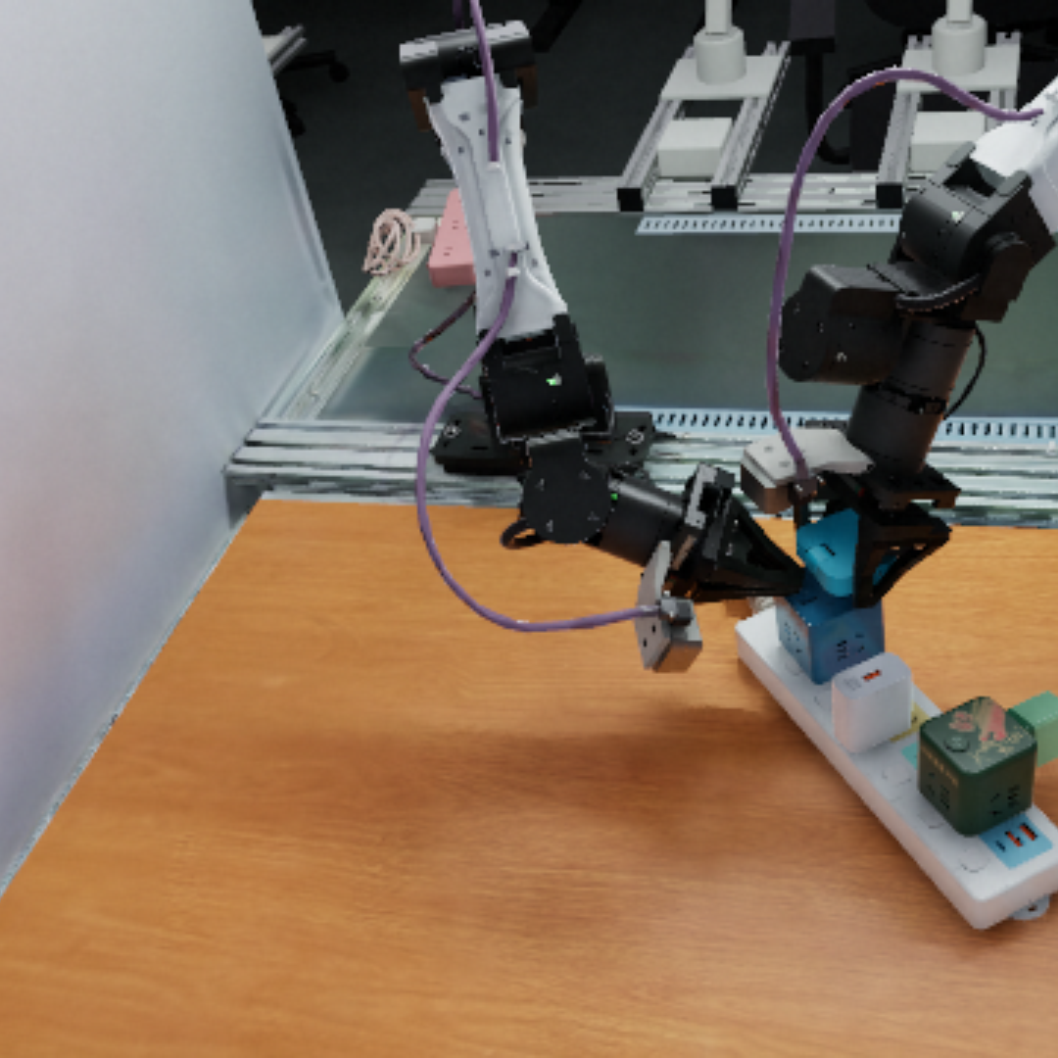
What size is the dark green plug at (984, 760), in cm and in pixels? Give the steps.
True size ≈ 8.2 cm
Opposite edges: (921, 793), (1032, 737)
Apparent size = sqrt((1032 - 921)^2 + (793 - 737)^2) = 124 px
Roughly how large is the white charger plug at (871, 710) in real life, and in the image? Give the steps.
True size ≈ 6.0 cm
Opposite edges: (871, 658), (871, 745)
Apparent size = 745 - 658 = 87 px
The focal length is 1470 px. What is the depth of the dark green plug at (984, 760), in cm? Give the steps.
Distance = focal length * true size / apparent size = 1470 * 8.2 / 124 = 97.2 cm
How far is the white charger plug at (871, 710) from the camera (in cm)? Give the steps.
Distance = focal length * true size / apparent size = 1470 * 6.0 / 87 = 101.4 cm
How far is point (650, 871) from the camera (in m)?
0.983
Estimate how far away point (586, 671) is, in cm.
114.1
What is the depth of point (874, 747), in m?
1.000
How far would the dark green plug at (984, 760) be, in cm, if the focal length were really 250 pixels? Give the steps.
Distance = focal length * true size / apparent size = 250 * 8.2 / 124 = 16.5 cm
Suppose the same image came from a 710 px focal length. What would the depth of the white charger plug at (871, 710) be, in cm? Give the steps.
Distance = focal length * true size / apparent size = 710 * 6.0 / 87 = 49.0 cm
